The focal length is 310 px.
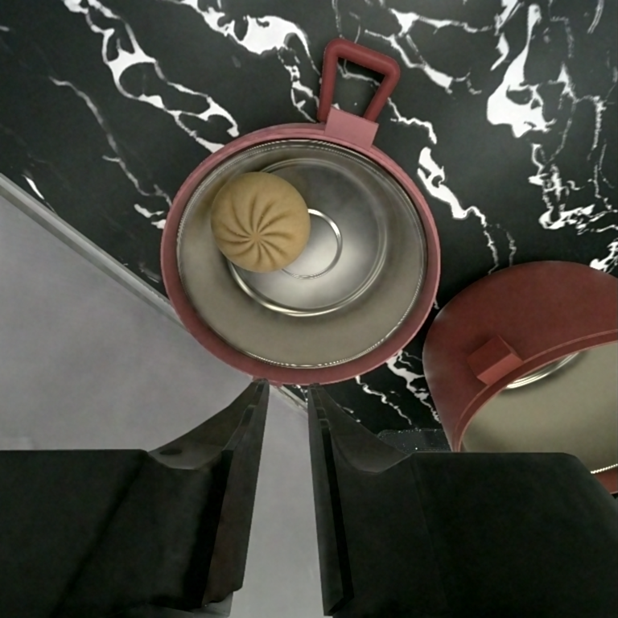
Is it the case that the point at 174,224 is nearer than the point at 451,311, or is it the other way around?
the point at 174,224

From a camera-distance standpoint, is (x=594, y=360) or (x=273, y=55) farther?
(x=594, y=360)

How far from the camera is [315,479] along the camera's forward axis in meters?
0.11

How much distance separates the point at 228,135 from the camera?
18.3 centimetres

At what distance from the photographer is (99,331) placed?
0.860 feet

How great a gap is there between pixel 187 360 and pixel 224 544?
0.27m

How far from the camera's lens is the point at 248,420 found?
0.09m

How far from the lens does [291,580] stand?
0.26 m

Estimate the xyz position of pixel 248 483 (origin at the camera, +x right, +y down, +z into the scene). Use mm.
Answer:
(-19, 53, 95)

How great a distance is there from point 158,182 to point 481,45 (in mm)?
196

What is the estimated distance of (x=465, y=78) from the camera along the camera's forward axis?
16.5 cm

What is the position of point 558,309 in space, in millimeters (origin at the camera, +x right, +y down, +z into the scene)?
(127, 0, 159)

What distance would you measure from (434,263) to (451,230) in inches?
2.72

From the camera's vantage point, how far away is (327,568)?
0.276 feet

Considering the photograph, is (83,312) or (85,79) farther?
(83,312)

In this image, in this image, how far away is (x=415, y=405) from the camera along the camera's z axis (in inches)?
12.03

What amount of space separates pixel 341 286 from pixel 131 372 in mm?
191
